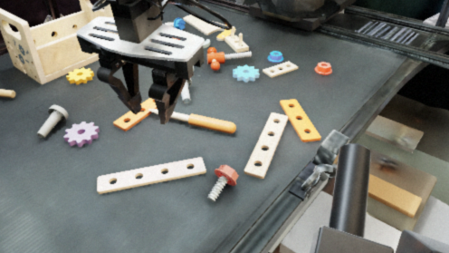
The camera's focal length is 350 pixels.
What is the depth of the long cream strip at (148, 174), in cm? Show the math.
Real span ≈ 15.2 cm
Edges: (96, 185), (204, 164)
Apparent span = √((204 - 96)² + (185 - 164)²) = 110 px
Distance = focal length × real span / apparent span = 350 × 15.2 / 110 = 48.4 cm
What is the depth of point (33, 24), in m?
0.870
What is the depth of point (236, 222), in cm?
42.5
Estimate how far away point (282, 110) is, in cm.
61.0
